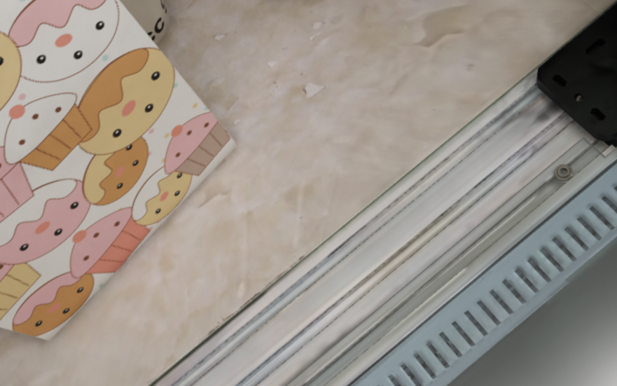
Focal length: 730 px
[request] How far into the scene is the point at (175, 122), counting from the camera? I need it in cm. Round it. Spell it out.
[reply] Forty-nine centimetres.
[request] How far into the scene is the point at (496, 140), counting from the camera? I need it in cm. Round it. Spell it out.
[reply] Fifty-two centimetres.
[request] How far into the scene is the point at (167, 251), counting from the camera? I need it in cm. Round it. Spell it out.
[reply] Fifty-five centimetres.
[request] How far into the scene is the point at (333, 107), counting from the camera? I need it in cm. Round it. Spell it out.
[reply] Fifty-six centimetres.
